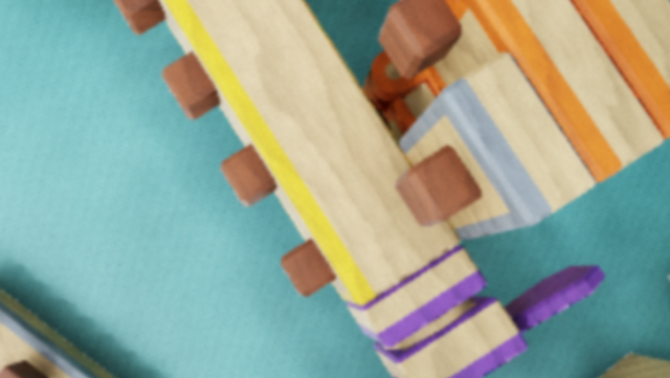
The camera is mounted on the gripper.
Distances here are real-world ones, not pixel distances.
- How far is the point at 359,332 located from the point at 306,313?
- 2.2 centimeters
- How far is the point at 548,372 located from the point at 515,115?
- 13.2 centimeters
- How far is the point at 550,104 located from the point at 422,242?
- 4.2 centimeters
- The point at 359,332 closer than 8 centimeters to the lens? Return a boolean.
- False
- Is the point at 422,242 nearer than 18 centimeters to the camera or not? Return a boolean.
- True
